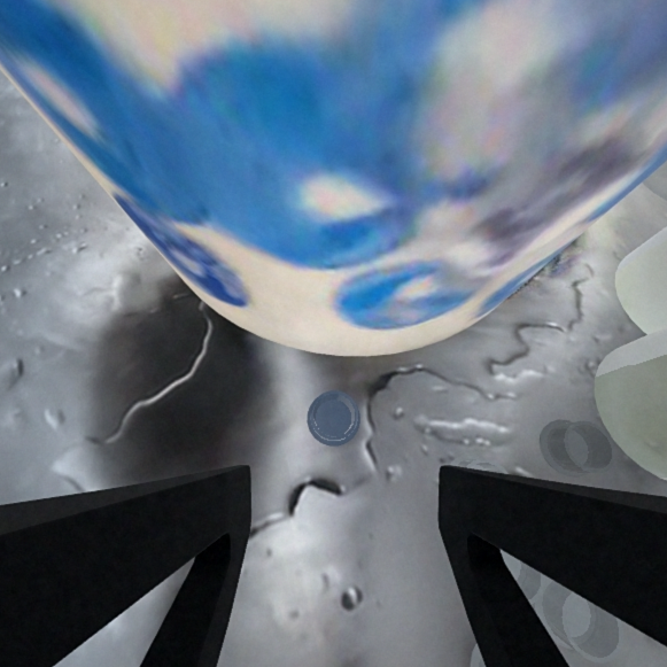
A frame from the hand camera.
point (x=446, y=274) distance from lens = 79 mm
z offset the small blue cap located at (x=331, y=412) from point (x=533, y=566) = 96 mm
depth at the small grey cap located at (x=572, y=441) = 132 mm
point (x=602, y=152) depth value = 51 mm
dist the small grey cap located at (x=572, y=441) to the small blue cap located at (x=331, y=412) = 102 mm
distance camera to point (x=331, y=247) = 67 mm
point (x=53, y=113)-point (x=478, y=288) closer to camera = point (x=53, y=113)
